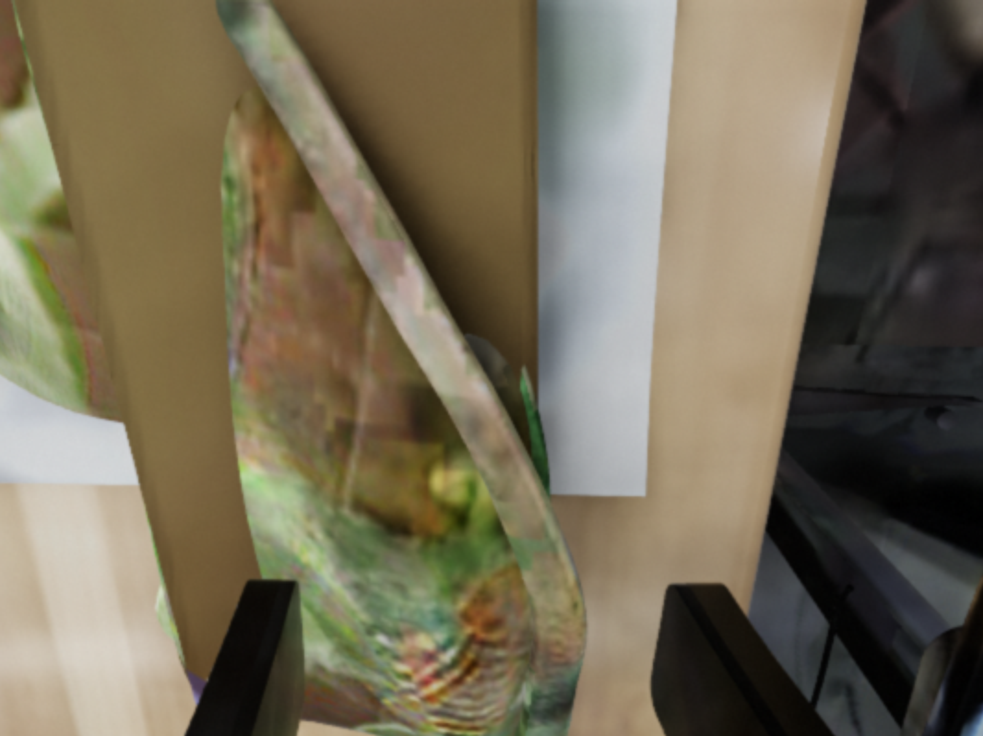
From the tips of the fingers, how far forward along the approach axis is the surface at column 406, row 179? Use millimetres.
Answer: 29 mm.
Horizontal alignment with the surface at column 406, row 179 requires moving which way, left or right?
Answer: Easy: left.
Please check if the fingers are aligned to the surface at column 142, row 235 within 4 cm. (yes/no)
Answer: No
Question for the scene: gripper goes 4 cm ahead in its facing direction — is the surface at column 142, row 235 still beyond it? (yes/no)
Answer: No
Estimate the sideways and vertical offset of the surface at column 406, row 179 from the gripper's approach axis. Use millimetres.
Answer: Aligning the claw with the surface at column 406, row 179 in the tool frame takes 11 mm to the left and 61 mm up.
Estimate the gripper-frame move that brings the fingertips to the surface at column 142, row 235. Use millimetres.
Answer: Move the gripper 50 mm to the left, 53 mm up and 20 mm forward.
